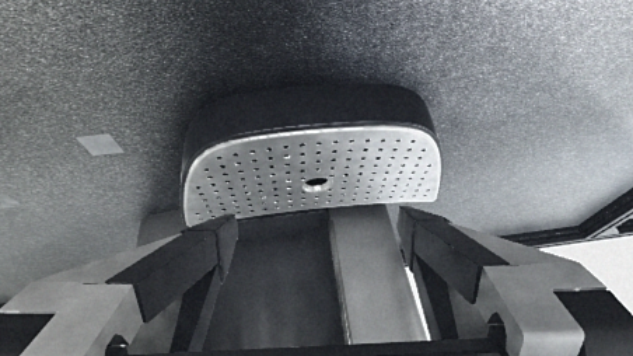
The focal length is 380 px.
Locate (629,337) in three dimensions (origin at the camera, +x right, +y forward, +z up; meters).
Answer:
(0.061, 0.073, -0.031)

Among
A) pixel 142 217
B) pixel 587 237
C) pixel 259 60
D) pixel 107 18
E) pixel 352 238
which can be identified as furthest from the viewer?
pixel 587 237

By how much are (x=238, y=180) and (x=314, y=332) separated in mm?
152

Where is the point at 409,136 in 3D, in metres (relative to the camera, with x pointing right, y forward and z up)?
(0.054, 0.213, 0.024)

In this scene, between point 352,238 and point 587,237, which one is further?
point 587,237

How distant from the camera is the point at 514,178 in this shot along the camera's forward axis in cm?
35.4

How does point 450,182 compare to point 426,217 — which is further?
point 450,182

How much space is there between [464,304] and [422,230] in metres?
0.028

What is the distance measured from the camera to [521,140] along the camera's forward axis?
29.5cm

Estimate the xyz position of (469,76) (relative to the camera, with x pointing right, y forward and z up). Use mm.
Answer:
(93, 223, 62)

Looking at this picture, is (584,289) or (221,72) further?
(221,72)

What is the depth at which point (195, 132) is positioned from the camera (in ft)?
0.705

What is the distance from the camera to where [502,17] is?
188 mm

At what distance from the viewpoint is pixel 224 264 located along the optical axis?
147mm

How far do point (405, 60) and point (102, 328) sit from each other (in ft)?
0.607

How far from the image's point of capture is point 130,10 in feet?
0.532

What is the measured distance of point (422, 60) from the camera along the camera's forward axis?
0.208 m

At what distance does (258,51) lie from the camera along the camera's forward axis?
18.9 centimetres

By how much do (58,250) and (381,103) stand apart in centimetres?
33.9

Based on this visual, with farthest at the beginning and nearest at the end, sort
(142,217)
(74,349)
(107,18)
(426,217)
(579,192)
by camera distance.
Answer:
(579,192), (142,217), (107,18), (426,217), (74,349)

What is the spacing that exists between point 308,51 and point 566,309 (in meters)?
0.158

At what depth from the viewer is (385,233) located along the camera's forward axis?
1.019 ft

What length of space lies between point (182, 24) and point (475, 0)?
13.9cm
